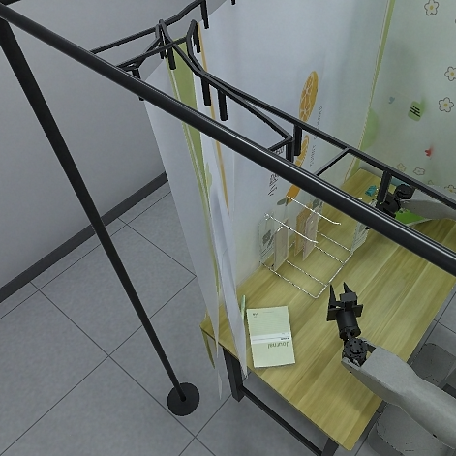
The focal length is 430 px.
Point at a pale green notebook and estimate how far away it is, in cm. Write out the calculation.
Location: (262, 330)
Opposite edges: (266, 307), (274, 367)
Size in pixels = sqrt((274 - 266)^2 + (367 - 307)^2) = 61 px
Actual size ≈ 20.6 cm
Depth = focal length * actual size / size in pixels = 430 * 20.6 / 61 = 145.2 cm
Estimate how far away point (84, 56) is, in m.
0.53
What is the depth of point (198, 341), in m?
2.19
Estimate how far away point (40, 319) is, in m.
2.24
